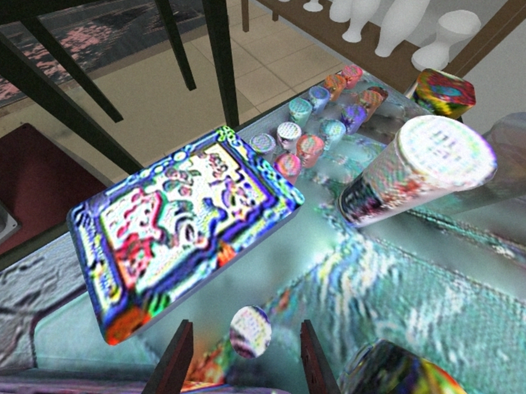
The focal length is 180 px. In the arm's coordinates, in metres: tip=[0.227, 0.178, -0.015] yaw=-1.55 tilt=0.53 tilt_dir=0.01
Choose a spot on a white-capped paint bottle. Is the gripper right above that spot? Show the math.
White-capped paint bottle: pixel (365, 196)
Going straight down, the gripper lands at: (248, 322)
Offset right in the picture ≈ 0.101 m
Offset up in the picture ≈ 0.096 m
Picture right, in the arm's axes = (cos(yaw), sin(yaw)) = (cos(-1.55), sin(-1.55)) = (0.021, -1.000)
Picture up, in the arm's axes = (-sin(yaw), cos(yaw)) = (1.000, 0.021)
Move = offset right × picture right + offset up × picture up = 0.101 × (0.021, -1.000) + 0.096 × (1.000, 0.021) = (0.098, -0.099) m
Target = tip + move = (0.227, 0.178) + (0.098, -0.099) = (0.325, 0.079) m
Length of the move = √(0.098² + (-0.099)²) = 0.139 m
Lined up (within 0.02 m)? 0.139 ≥ 0.02, so no
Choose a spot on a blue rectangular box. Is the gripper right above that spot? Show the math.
Blue rectangular box: pixel (130, 243)
Going straight down, the gripper lands at: (248, 322)
Offset right in the picture ≈ -0.111 m
Offset up in the picture ≈ 0.060 m
Picture right, in the arm's axes = (cos(yaw), sin(yaw)) = (cos(-1.55), sin(-1.55)) = (0.021, -1.000)
Picture up, in the arm's axes = (-sin(yaw), cos(yaw)) = (1.000, 0.021)
Move = offset right × picture right + offset up × picture up = -0.111 × (0.021, -1.000) + 0.060 × (1.000, 0.021) = (0.058, 0.112) m
Target = tip + move = (0.227, 0.178) + (0.058, 0.112) = (0.285, 0.290) m
Length of the move = √(0.058² + 0.112²) = 0.126 m
Lined up (within 0.02 m)? 0.126 ≥ 0.02, so no
